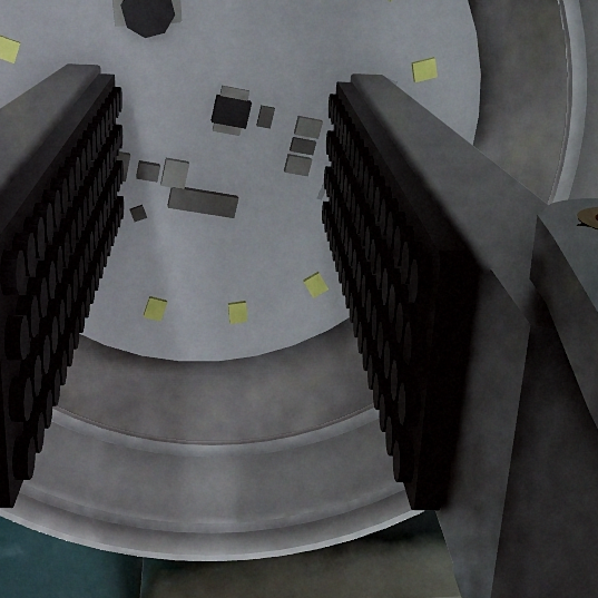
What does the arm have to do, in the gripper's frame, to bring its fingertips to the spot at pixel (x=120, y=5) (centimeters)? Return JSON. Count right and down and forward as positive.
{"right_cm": -1.3, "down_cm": -1.9, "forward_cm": 0.7}

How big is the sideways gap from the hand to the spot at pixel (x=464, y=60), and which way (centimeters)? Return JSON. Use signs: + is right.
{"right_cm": 3.5}

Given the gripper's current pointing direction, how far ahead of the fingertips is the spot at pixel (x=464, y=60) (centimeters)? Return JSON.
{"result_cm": 1.6}

